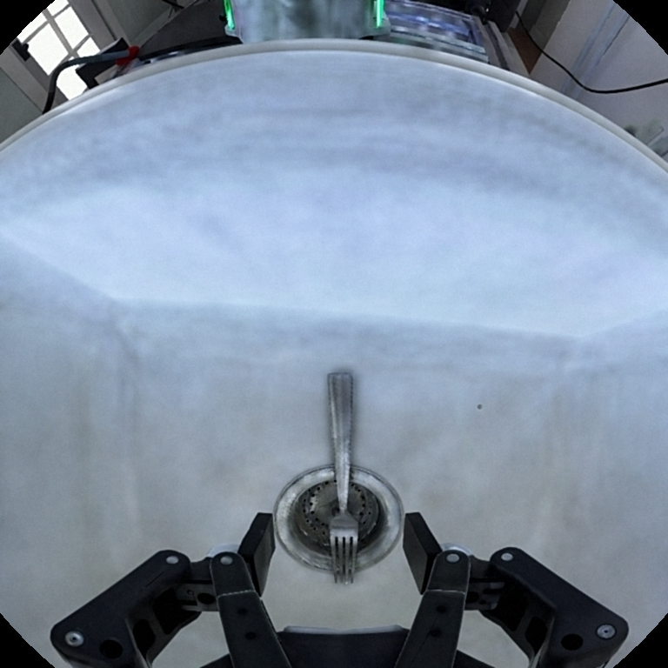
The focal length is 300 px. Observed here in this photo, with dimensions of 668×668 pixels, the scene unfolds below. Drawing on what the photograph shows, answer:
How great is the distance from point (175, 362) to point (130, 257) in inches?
5.40

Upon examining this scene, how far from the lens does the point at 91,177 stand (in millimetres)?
70

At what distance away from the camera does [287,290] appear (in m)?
0.177

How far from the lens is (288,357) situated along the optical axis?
0.246 meters

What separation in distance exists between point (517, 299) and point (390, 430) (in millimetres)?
148

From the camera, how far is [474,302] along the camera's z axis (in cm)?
16.3

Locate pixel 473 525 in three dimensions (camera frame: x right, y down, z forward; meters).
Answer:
(0.133, 0.183, 0.224)

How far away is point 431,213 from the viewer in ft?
0.292

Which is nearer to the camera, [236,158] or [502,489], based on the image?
[236,158]

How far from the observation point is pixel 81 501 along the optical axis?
18.6cm

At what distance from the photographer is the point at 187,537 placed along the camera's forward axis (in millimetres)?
223

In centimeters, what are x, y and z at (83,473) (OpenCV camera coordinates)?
(-24.2, 13.5, 19.6)

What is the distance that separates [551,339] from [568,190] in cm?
20.2

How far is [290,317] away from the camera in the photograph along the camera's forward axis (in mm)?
224

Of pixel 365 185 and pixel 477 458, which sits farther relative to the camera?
pixel 477 458

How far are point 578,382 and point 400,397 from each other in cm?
18.6
